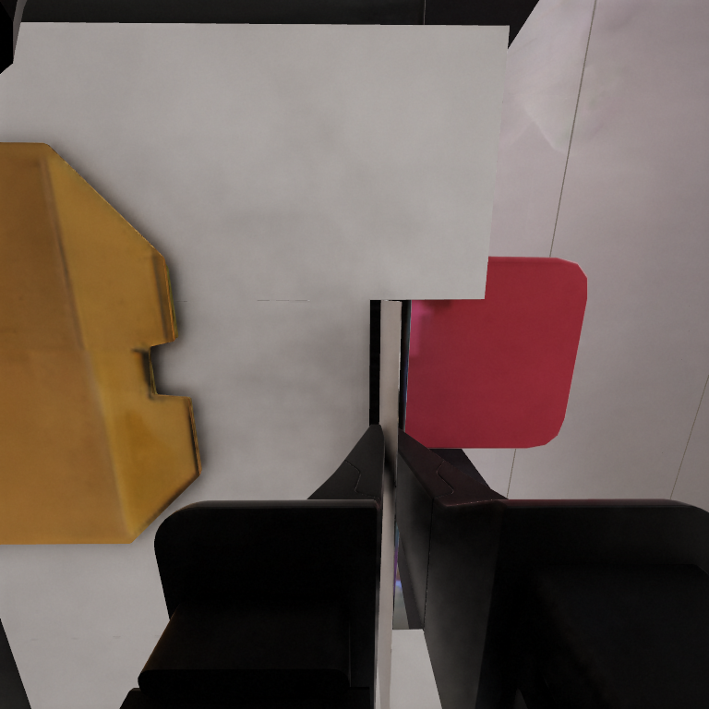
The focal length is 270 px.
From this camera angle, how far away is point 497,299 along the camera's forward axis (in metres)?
0.415

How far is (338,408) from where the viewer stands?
0.126 meters

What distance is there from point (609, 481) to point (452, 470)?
1.346 m

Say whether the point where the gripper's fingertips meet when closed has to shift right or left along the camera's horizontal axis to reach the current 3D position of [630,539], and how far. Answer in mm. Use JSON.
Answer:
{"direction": "right", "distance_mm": 25}

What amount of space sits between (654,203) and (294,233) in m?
1.190

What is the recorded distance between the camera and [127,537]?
0.437ft

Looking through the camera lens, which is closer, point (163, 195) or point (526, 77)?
point (163, 195)

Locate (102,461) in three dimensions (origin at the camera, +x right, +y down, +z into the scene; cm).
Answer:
(-11.5, 4.9, 12.5)

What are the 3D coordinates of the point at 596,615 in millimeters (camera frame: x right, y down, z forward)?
(27, 29, 30)

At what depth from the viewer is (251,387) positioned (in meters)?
0.123

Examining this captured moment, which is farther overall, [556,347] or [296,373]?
[556,347]

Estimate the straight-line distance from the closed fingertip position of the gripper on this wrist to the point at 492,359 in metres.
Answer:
0.388

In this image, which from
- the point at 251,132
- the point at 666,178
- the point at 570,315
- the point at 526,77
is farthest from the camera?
the point at 666,178

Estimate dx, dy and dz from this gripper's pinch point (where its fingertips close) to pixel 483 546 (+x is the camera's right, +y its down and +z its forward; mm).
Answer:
(8, -6, -70)

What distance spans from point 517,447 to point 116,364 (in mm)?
545

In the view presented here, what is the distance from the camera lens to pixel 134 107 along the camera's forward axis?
0.100m

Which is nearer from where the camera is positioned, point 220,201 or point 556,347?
point 220,201

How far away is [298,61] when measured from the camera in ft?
0.322

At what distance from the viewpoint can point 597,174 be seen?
775mm

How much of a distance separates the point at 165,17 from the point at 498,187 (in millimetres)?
905

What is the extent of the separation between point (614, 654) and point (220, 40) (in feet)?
0.568

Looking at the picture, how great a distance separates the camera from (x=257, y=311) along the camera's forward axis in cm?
11.6

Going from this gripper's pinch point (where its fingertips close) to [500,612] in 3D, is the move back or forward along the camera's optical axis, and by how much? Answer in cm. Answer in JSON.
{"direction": "back", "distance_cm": 7.1}

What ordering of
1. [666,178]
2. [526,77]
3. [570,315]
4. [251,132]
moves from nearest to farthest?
[251,132]
[570,315]
[526,77]
[666,178]

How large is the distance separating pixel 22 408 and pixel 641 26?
4.504 ft

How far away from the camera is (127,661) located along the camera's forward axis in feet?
0.509

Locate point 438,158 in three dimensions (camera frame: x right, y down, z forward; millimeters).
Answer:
(32, -76, 105)
